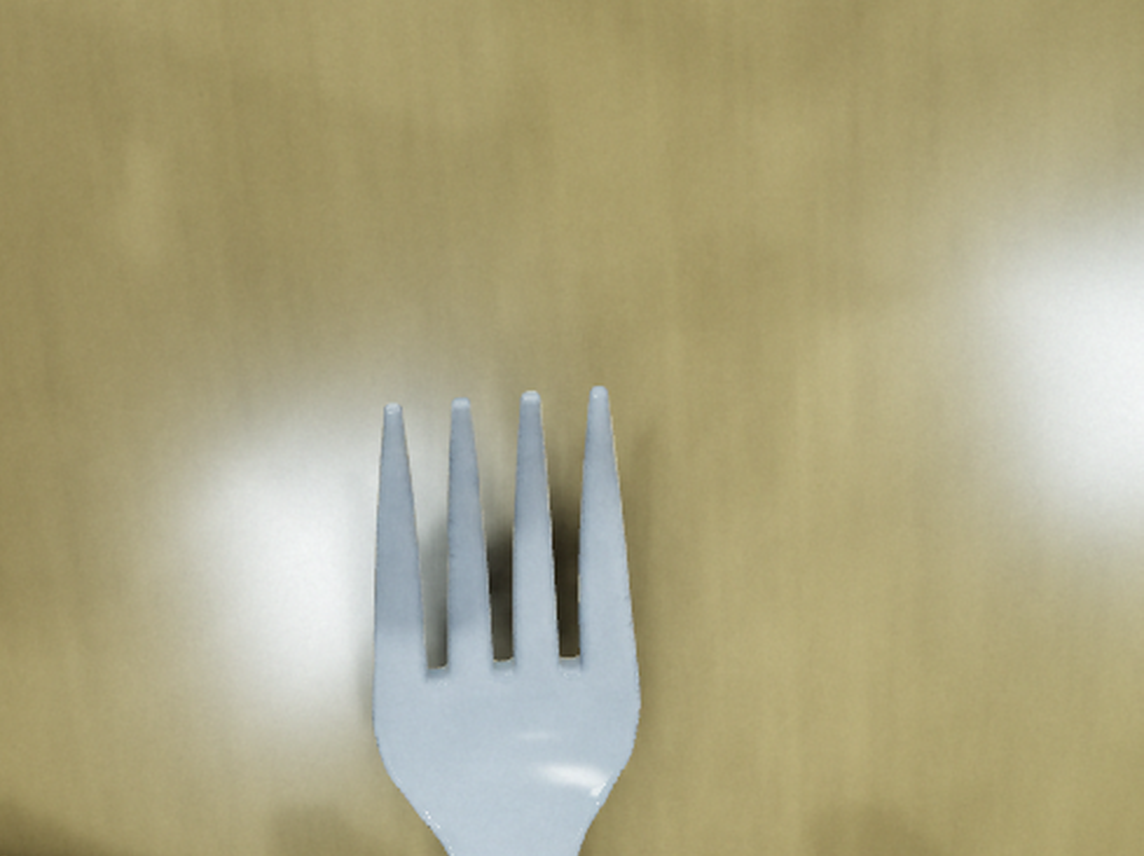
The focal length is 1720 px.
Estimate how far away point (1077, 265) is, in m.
0.15
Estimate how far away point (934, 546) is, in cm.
16.0
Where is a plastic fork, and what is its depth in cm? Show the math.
Position in the image: (494, 801)
Endpoints: (379, 751), (631, 751)
Size in the image = 631 - 379 = 252 px
Physical size ≈ 2.4 cm
Distance from the camera = focal length × physical size / size in the image = 1720 × 2.4 / 252 = 16.4 cm
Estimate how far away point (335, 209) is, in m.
0.15
